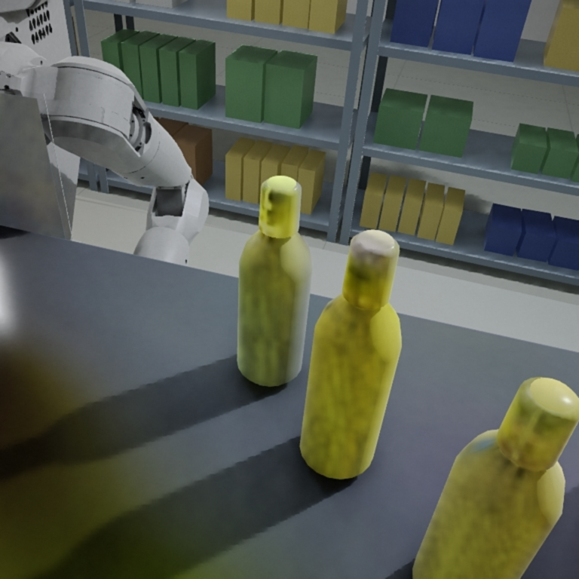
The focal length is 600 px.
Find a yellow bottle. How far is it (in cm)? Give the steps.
Position in the image: (286, 269)
Edges: (239, 276), (311, 285)
Size in pixels = √((311 - 239)² + (285 - 276)²) = 73 px
Physical size ≈ 3.6 cm
Depth = focal length · physical size / size in pixels = 600 · 3.6 / 73 = 29.6 cm
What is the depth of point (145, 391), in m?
0.323
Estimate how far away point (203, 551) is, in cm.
25.6
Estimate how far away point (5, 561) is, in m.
0.247
